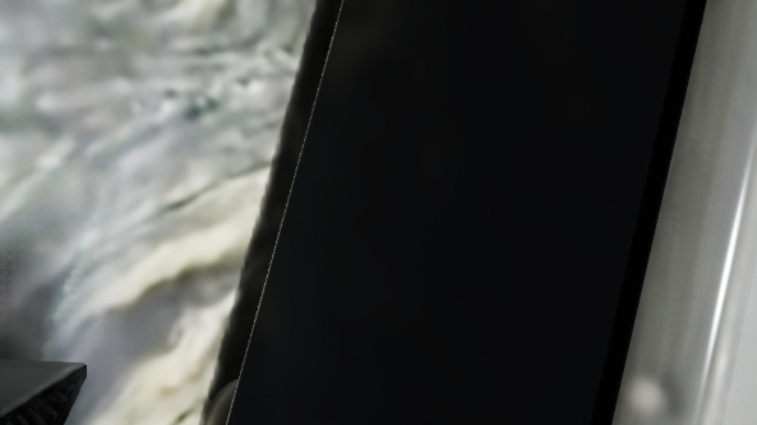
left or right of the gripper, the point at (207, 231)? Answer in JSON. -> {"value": "right"}
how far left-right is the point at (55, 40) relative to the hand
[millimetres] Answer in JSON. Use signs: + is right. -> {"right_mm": -15}
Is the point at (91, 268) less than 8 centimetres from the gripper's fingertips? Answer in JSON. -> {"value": true}
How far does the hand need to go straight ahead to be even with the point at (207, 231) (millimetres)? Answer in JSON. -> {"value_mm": 57}
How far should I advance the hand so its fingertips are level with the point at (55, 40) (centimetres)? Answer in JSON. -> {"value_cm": 2.3}
